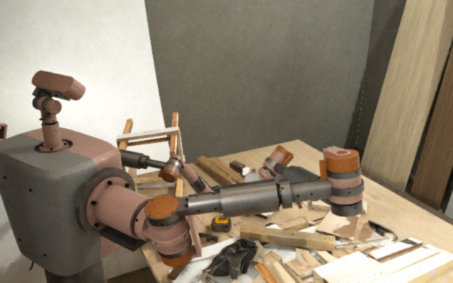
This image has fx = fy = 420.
Q: Set the gripper width for the black plastic bag at column 228, row 257: how wide is it in meters?
A: ~0.18 m
Q: Which one is closer up, the wooden batten at column 207, row 162 or the black plastic bag at column 228, row 257?
A: the black plastic bag
Q: Give me the depth of the broad white slat at column 337, row 269. Use meters.
A: ~1.47 m
Q: Please compute the straight-line distance between the yellow tape measure at column 225, row 228 and the black plastic bag at column 228, row 257. Use meters.
A: ~0.30 m
